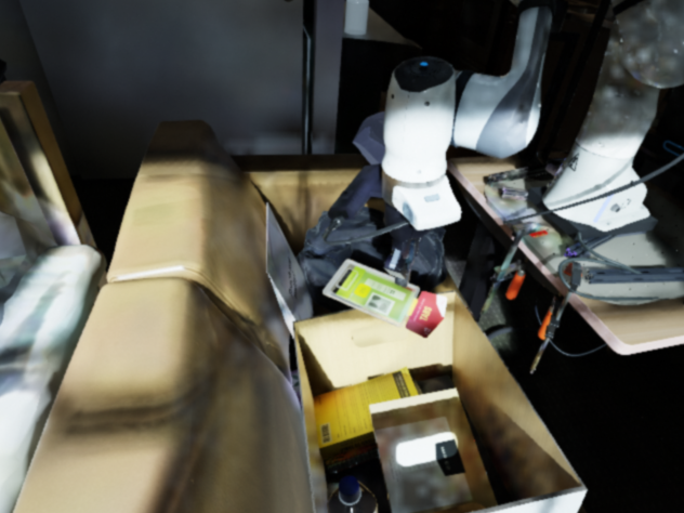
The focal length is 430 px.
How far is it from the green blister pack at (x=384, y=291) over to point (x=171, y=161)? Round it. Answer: 51 centimetres.
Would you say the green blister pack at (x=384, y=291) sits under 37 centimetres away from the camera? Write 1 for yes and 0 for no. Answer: 0
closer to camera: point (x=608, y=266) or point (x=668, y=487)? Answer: Point (x=608, y=266).
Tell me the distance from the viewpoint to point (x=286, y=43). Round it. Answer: 214 centimetres.
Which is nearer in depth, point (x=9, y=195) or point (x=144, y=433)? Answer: Point (x=144, y=433).
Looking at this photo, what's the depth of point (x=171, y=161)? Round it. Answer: 87 centimetres.
